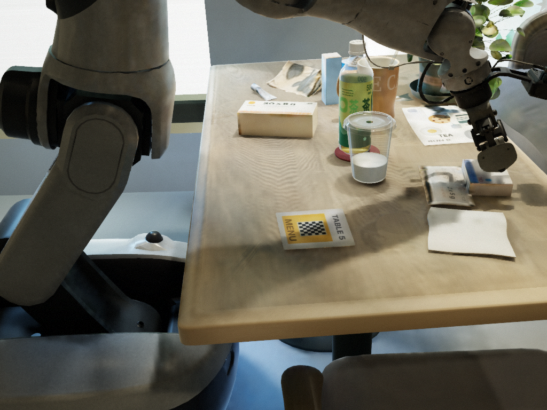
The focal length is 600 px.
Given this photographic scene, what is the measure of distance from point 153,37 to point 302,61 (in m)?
0.768

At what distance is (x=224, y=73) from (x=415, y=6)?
0.931 meters

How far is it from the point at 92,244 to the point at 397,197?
3.052 feet

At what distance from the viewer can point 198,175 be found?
115.6 centimetres

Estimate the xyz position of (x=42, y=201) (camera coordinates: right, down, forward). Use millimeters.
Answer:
(-455, -7, 1188)

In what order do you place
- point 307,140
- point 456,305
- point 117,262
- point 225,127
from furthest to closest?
point 117,262, point 225,127, point 307,140, point 456,305

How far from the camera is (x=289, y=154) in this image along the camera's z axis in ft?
3.990

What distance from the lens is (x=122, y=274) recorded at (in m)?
1.575

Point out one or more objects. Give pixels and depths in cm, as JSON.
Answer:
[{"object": "yellow menu card", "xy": [311, 230], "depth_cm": 95.2}, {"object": "printed paper leaflet", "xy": [431, 127], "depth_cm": 129.7}, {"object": "white paper sheet", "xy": [462, 228], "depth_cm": 93.4}]

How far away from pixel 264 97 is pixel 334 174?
0.459 m

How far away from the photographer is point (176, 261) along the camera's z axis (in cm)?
157.4

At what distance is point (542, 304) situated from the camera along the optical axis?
785mm

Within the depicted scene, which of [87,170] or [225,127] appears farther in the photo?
[225,127]

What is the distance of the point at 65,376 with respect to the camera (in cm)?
122.1

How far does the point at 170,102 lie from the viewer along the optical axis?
1.176 metres

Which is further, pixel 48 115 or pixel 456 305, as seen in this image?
pixel 48 115

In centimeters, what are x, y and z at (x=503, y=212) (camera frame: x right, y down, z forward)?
(37.4, 1.3, 97.8)

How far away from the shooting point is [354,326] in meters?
0.785
